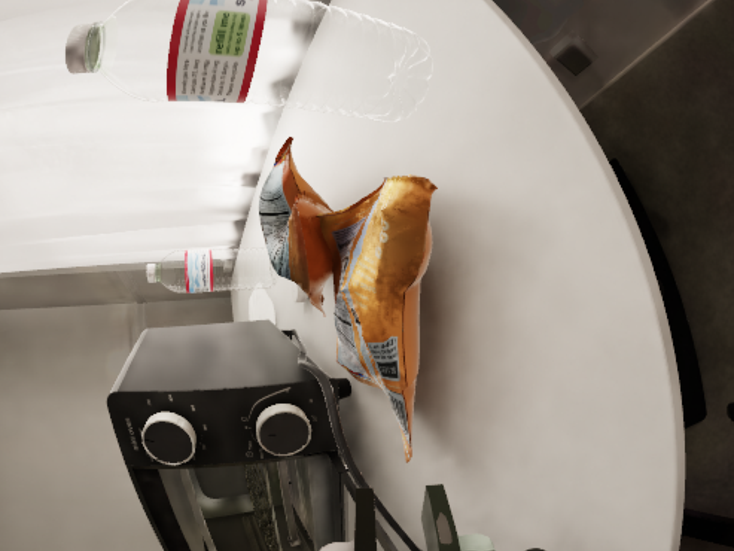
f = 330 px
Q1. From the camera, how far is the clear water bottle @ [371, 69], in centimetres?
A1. Approximately 14.2 cm

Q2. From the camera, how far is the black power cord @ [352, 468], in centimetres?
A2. Approximately 15.6 cm

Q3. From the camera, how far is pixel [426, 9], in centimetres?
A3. Approximately 16.0 cm

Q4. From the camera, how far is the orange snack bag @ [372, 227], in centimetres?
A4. Approximately 15.9 cm

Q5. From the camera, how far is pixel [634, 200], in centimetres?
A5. Approximately 58.1 cm

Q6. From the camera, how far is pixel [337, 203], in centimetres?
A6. Approximately 28.6 cm

